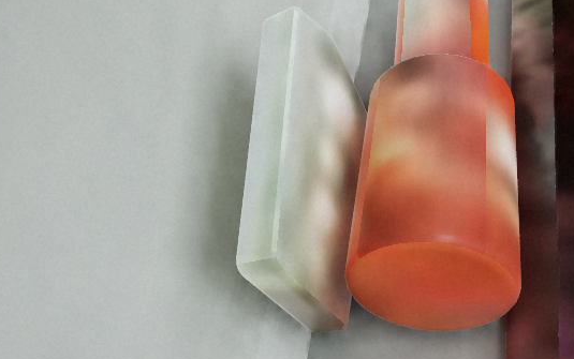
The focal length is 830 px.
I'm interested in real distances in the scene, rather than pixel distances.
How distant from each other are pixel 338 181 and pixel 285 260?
3.2 cm

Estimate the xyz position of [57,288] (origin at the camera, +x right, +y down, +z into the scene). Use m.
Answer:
(-0.032, 0.015, 0.117)

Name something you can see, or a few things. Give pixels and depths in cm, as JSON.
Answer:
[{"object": "orange bottle", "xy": [420, 177], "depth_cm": 14.2}]

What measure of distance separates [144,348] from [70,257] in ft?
0.075

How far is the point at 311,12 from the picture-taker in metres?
0.220

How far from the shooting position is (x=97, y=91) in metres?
0.130

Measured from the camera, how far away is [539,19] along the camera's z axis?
193 millimetres

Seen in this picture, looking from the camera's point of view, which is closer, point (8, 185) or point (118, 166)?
point (8, 185)

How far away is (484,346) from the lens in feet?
0.494

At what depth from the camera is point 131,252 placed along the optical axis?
0.134 m

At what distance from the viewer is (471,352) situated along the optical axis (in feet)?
0.495

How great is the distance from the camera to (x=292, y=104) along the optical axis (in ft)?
0.467

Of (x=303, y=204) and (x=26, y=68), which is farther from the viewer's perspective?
(x=303, y=204)

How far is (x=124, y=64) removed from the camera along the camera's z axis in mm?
138

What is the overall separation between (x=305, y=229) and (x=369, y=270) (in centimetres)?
1.3

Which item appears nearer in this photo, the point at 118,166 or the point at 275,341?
the point at 118,166

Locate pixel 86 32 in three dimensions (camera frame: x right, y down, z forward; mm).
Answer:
(-31, -23, 129)

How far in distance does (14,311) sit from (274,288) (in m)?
0.046
